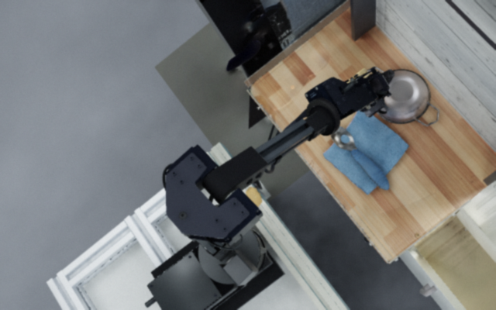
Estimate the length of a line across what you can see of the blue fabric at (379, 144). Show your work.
True span ~ 10.3 cm
Opposite edges: (352, 119), (398, 161)
Apparent span = sqrt((398 - 352)**2 + (161 - 119)**2) = 62 px
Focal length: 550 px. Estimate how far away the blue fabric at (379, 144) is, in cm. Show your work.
Depth = focal length * true span / apparent span = 550 * 10.3 / 62 = 91.4 cm
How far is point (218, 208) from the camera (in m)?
0.549
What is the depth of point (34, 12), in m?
1.754
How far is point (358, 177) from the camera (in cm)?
90.7
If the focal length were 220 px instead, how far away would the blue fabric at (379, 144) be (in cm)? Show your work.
Depth = focal length * true span / apparent span = 220 * 10.3 / 62 = 36.5 cm
